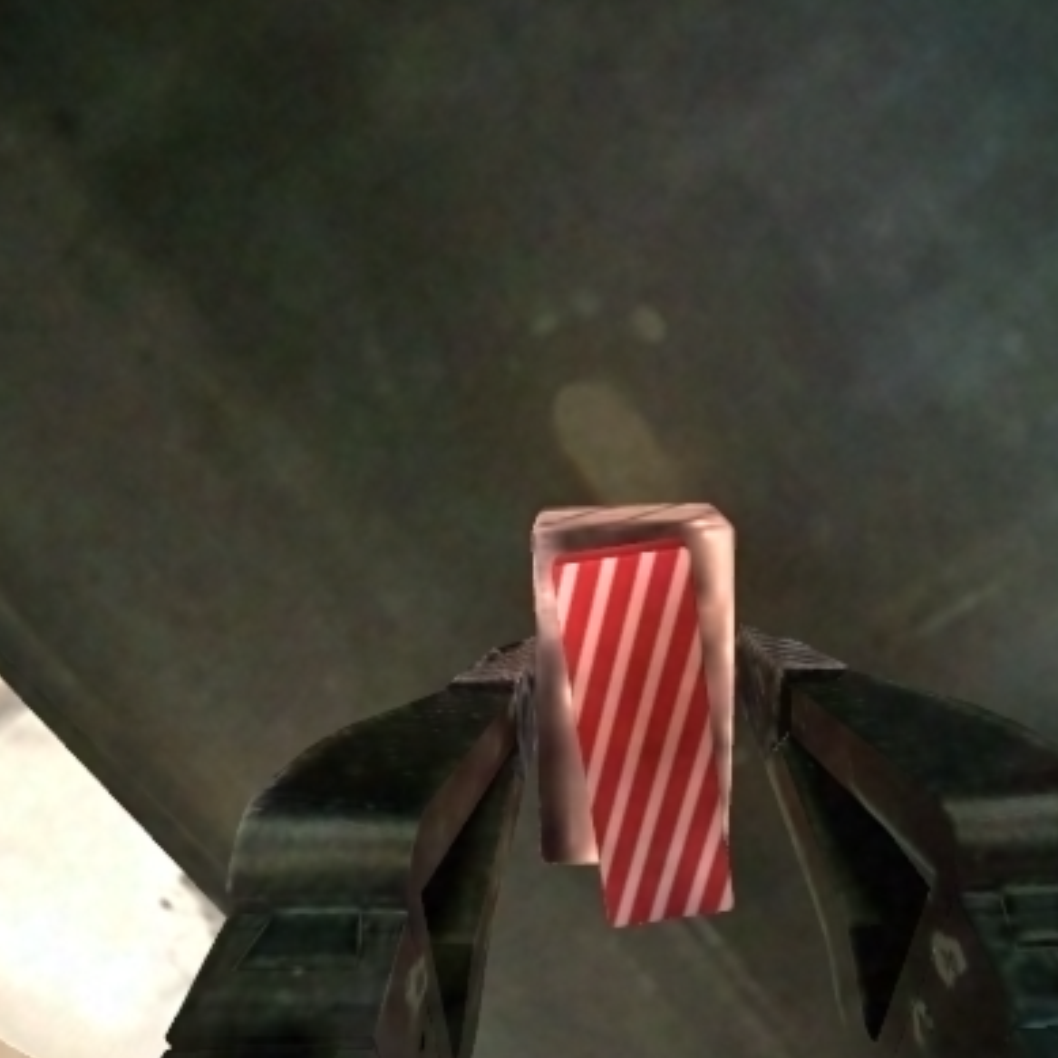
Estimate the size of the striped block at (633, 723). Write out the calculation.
Real span ≈ 8.0 cm
Edges: (633, 506), (633, 924)
Span in the image = 924 - 506 = 418 px
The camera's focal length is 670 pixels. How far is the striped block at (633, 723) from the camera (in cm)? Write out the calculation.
Distance from the camera = focal length × real span / span in the image = 670 × 8.0 / 418 = 12.8 cm
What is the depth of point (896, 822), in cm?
8.3
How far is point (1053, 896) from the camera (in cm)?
7.2
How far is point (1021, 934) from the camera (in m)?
0.069
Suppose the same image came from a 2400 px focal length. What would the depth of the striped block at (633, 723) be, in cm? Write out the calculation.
Distance from the camera = focal length × real span / span in the image = 2400 × 8.0 / 418 = 45.9 cm
